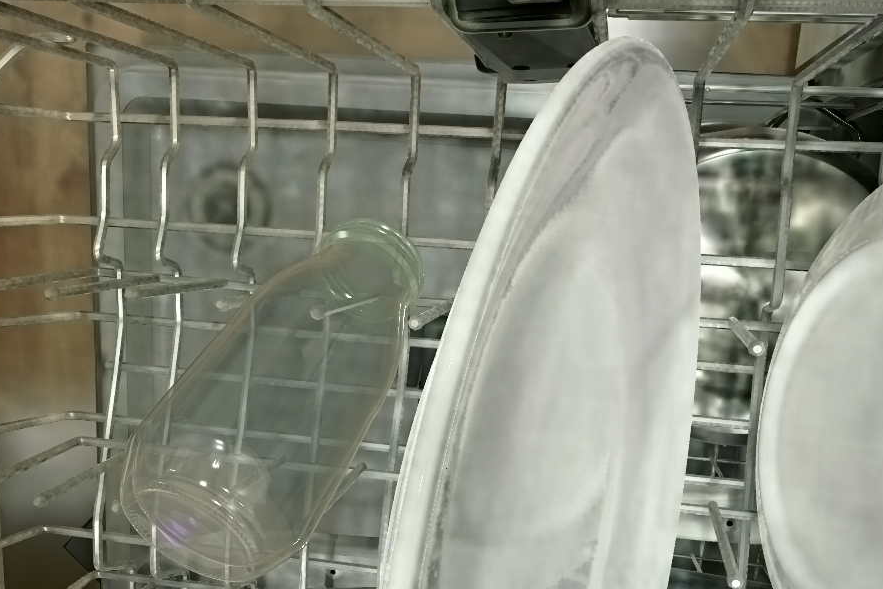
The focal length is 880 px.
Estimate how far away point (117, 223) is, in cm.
44.0
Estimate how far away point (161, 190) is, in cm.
43.2
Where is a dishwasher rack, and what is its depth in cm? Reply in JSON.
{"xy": [533, 2], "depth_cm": 25.7}
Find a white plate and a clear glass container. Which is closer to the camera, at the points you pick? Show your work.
White plate: pixel (512, 413), depth ≈ 15.8 cm
Clear glass container: pixel (200, 489), depth ≈ 28.8 cm
Comparison: 15.8 < 28.8
Closer: white plate
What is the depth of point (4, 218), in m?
0.42
